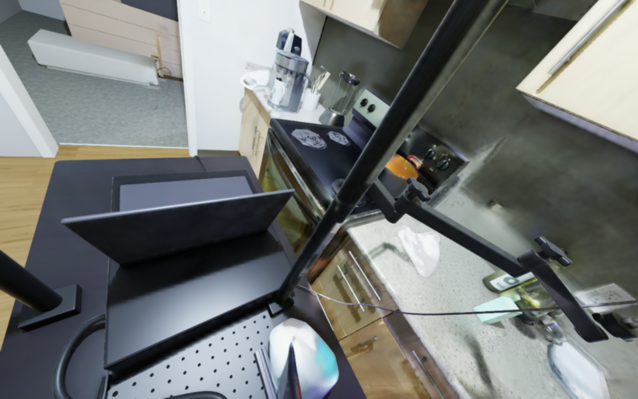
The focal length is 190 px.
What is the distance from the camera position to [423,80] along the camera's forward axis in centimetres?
16.9

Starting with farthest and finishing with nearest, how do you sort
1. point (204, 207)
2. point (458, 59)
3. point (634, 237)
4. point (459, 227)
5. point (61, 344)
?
1. point (634, 237)
2. point (61, 344)
3. point (204, 207)
4. point (459, 227)
5. point (458, 59)

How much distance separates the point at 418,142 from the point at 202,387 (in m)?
1.18

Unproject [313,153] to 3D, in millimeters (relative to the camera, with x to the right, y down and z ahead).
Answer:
(-27, -233, 994)

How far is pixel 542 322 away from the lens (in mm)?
730

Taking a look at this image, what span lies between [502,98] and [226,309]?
1268 mm

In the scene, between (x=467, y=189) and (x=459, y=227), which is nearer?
(x=459, y=227)

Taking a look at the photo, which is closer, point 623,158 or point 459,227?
point 459,227

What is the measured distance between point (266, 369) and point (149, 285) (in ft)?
1.03

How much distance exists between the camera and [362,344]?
0.78 metres

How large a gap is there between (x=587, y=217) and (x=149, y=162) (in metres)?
1.61

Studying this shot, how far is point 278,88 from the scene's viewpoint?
1.25 meters

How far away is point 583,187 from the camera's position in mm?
691

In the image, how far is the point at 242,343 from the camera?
1.513ft

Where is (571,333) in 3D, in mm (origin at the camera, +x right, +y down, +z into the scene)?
(977, 520, 752)

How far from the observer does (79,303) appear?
414 millimetres

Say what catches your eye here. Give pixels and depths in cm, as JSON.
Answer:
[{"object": "laptop", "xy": [165, 221], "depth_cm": 32.6}, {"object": "white rounded gadget", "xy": [314, 369], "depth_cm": 39.1}, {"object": "blender jar", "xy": [344, 83], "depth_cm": 126.5}, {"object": "white cloth", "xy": [423, 259], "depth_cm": 78.8}]

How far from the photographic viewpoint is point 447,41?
151 millimetres
